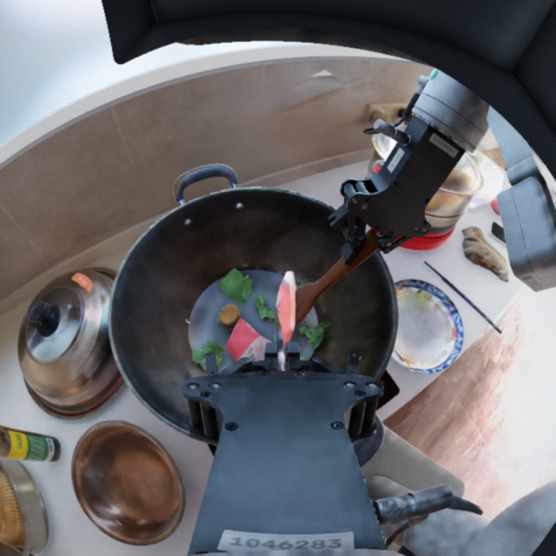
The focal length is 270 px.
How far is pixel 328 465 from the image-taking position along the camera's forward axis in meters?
0.066

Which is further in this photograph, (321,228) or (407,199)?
(321,228)

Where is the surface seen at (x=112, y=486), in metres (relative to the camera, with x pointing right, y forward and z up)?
(-0.281, 0.306, -0.355)

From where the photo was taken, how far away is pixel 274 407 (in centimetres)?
9.8

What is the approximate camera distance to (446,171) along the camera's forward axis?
0.573 feet

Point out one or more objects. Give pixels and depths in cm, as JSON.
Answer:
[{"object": "green leafy vegetable", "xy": [232, 280], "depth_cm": 44.8}, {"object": "copper-brown metal bowl", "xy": [124, 486], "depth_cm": 31.2}, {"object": "brownish cloth", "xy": [491, 261], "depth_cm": 53.2}]

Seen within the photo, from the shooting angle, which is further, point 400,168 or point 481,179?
point 481,179

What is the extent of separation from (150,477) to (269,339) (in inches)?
12.34

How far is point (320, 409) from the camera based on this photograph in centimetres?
9.5

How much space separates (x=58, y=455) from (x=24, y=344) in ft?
0.746

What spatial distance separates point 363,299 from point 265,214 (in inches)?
7.88

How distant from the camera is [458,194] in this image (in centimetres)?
39.9

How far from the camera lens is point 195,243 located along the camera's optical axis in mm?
414

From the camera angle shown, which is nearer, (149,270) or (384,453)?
(149,270)

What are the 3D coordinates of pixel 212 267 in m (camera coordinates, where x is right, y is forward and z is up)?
(-0.108, 0.440, 0.018)

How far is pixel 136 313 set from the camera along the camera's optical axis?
326mm

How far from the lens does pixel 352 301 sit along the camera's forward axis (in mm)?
376

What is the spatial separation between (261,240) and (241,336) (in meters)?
0.164
